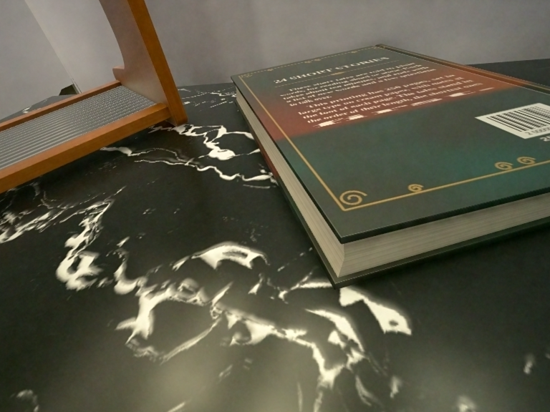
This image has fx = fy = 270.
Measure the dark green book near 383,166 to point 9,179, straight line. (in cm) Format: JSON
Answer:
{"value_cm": 23.3}
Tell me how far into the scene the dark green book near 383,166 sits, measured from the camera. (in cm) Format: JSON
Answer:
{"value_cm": 11.0}
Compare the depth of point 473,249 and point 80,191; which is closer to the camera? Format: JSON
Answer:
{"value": "point 473,249"}
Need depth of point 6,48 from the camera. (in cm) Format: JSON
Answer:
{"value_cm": 40.4}
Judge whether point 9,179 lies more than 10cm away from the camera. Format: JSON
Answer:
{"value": true}
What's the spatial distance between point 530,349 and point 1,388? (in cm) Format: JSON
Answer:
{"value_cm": 16.0}
